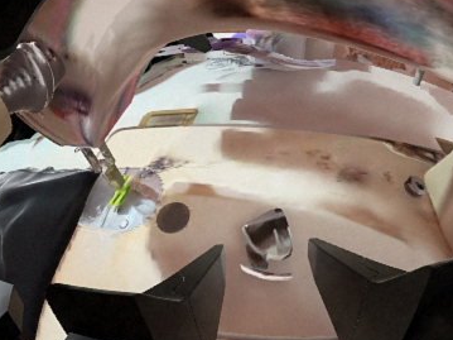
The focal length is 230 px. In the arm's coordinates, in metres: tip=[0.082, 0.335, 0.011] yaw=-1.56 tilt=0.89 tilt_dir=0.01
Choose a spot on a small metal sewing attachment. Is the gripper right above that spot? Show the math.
Small metal sewing attachment: at (263, 245)
Where the gripper would land: (265, 266)
Error right in the picture ≈ -0.001 m
Error up in the picture ≈ 0.013 m
Picture right, in the arm's axes = (cos(yaw), sin(yaw)) = (cos(-1.56), sin(-1.56)) = (0.011, -1.000)
Picture up, in the arm's axes = (-sin(yaw), cos(yaw)) = (1.000, 0.011)
Move = error right * picture right + error up * picture up = -0.001 * (0.011, -1.000) + 0.013 * (1.000, 0.011) = (0.013, 0.001) m
Goal = tip + move = (0.082, 0.335) + (0.013, 0.001) = (0.095, 0.336) m
Distance to move = sqrt(0.013^2 + 0.001^2) = 0.013 m
Lined up (within 0.02 m)? 0.013 < 0.02, so yes
